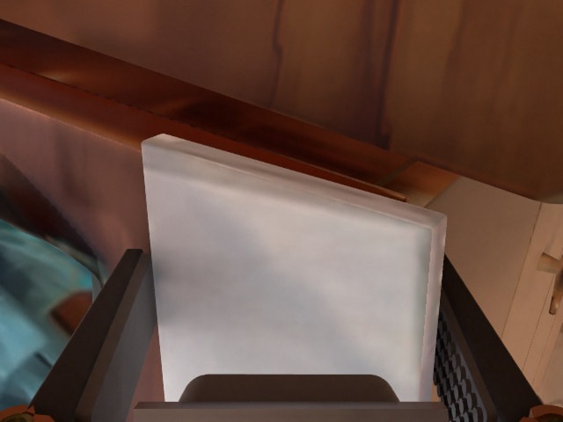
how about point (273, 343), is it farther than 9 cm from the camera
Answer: Yes
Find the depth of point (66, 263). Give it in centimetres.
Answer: 19.0 cm
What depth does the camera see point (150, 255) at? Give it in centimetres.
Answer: 17.1 cm
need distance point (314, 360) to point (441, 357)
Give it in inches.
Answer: 1.1 in
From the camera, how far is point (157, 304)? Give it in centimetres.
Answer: 17.4 cm
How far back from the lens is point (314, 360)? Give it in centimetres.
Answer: 14.8 cm
